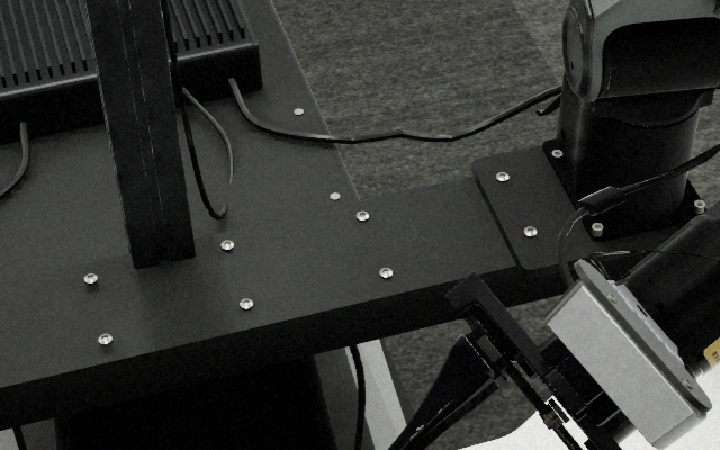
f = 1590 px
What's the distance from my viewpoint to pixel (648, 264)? 708 millimeters.
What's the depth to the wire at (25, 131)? 1121 millimeters.
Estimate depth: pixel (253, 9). 1250 millimeters.
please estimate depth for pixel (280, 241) 1025 millimeters.
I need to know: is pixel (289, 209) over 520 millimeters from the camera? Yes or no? Yes.
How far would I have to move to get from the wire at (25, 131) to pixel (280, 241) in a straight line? 221 millimeters.
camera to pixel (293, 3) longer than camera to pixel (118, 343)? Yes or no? Yes.
